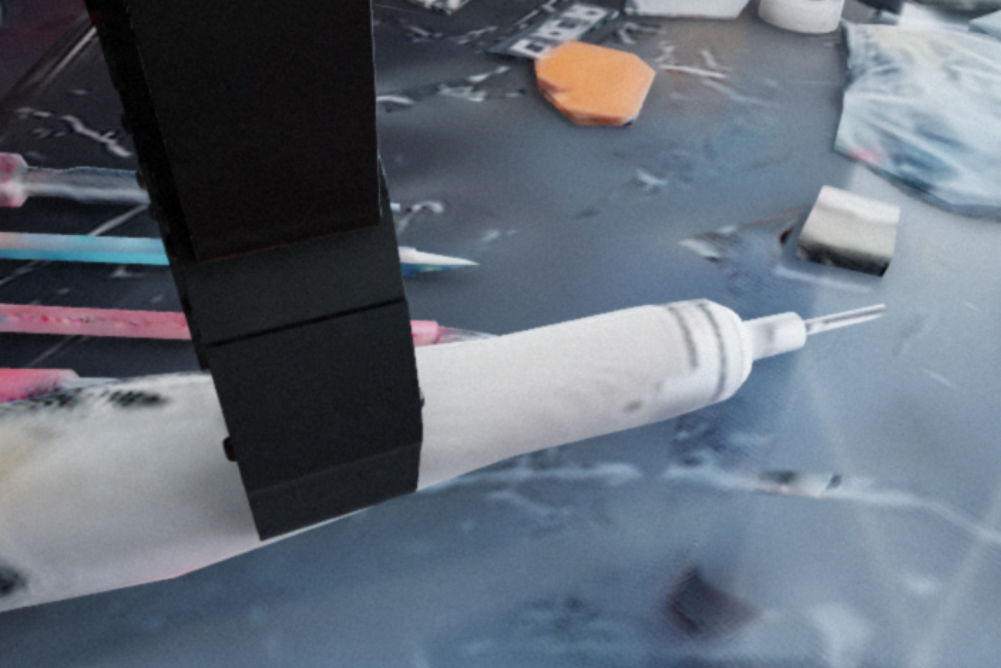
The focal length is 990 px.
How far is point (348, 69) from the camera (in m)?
0.107
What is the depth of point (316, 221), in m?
0.124
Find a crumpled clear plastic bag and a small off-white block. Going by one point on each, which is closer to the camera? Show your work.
Crumpled clear plastic bag: pixel (977, 154), depth ≈ 38.7 cm
Small off-white block: pixel (852, 231), depth ≈ 33.6 cm
Compare the depths: 33.6 < 38.7
Answer: small off-white block
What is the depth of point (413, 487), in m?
0.173
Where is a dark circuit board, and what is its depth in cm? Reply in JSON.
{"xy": [588, 14], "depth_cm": 49.1}
